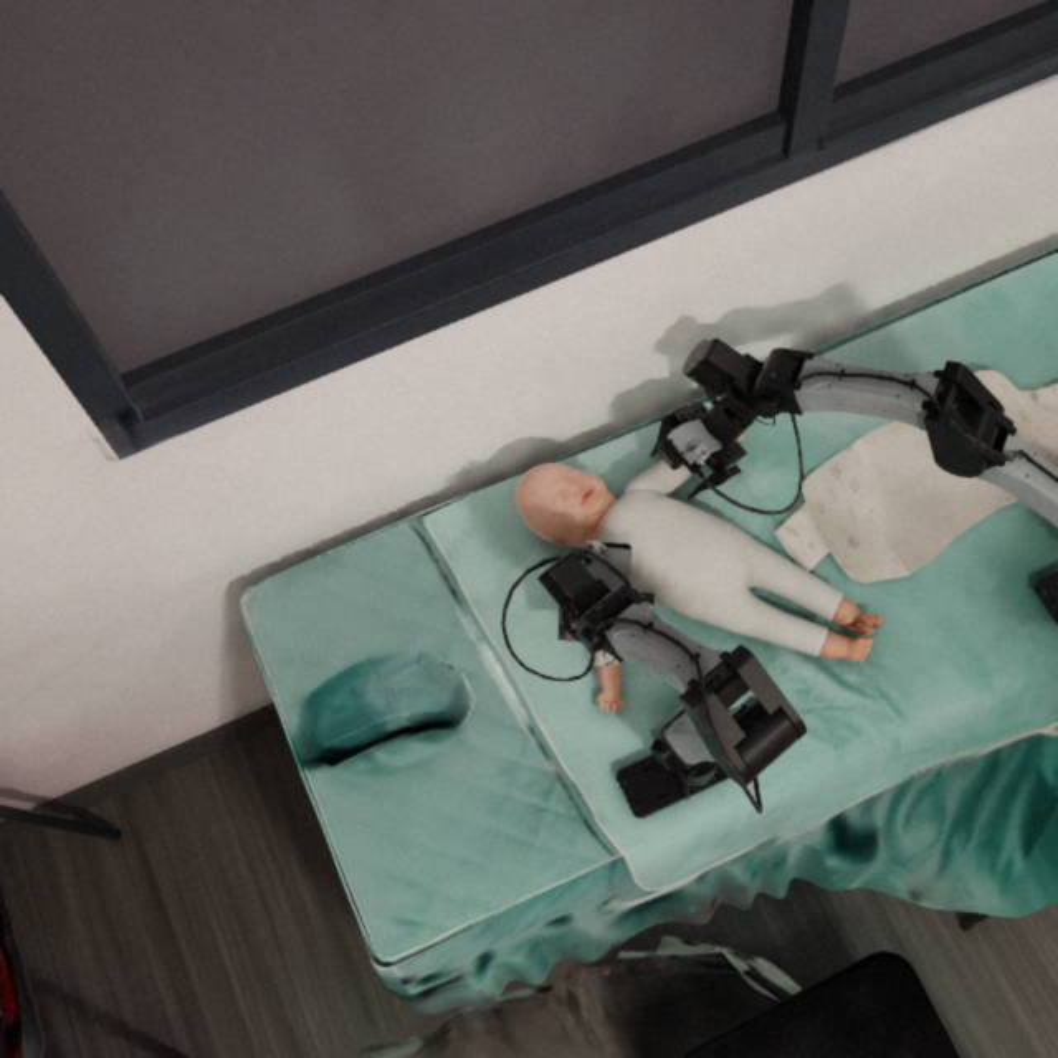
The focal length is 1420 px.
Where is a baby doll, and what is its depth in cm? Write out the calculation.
Pixel: (703, 546)
Edges: (545, 463), (871, 648)
Apparent span = sqrt((871 - 545)^2 + (648 - 463)^2) = 375 px
Real span: about 51.3 cm
Depth = focal length * real span / apparent span = 1420 * 51.3 / 375 = 194.3 cm
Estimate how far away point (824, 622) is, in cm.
198.1
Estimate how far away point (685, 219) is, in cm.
179.5
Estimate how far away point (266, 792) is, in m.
2.629
